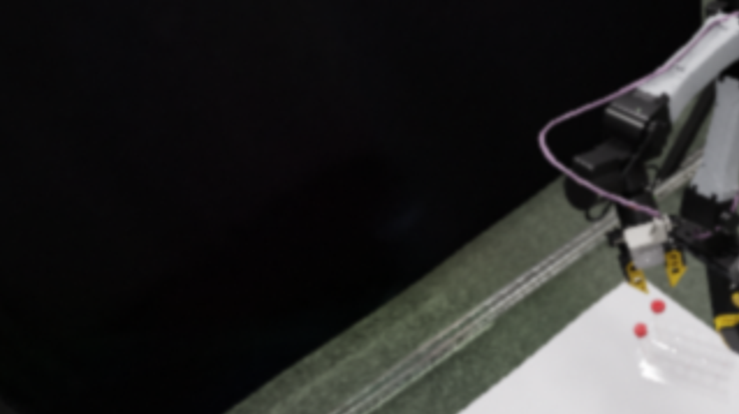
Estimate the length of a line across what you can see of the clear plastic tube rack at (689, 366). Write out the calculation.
Real span ≈ 10.4 cm
Edges: (682, 388), (703, 328)
Apparent span = sqrt((703 - 682)^2 + (388 - 328)^2) = 64 px
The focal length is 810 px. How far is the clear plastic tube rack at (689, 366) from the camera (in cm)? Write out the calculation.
Depth = focal length * real span / apparent span = 810 * 10.4 / 64 = 131.6 cm
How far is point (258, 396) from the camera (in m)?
2.405
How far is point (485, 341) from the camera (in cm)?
225.7
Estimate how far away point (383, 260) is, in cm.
222.3
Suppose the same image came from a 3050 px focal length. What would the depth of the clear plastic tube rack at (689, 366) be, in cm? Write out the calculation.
Depth = focal length * real span / apparent span = 3050 * 10.4 / 64 = 495.6 cm
